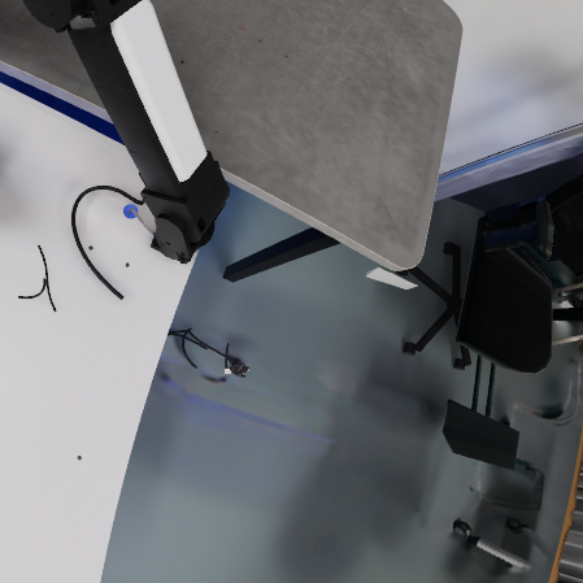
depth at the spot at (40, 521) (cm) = 41
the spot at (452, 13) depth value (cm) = 96
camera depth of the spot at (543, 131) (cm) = 126
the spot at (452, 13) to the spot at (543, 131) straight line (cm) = 55
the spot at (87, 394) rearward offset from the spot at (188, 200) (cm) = 6
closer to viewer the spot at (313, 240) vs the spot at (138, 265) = spot at (138, 265)
